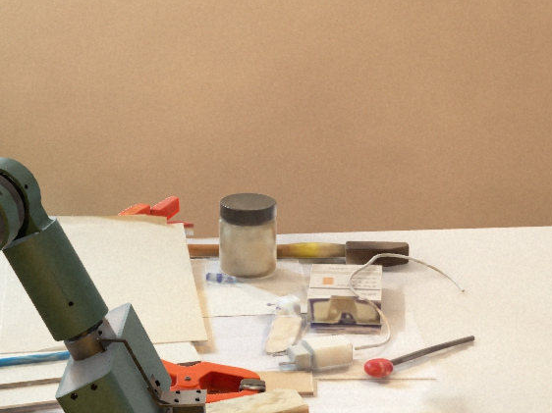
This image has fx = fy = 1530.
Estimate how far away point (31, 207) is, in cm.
111.6
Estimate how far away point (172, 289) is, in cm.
169.9
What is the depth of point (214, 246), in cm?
183.4
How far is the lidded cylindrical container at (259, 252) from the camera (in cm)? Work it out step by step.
Real size ≈ 6.6 cm
Opposite edges: (219, 247), (276, 247)
Size in the image = 276 − 219 = 57 px
Distance from the camera = focal length × real size ÷ size in the image = 1530 × 6.6 ÷ 57 = 177.2 cm
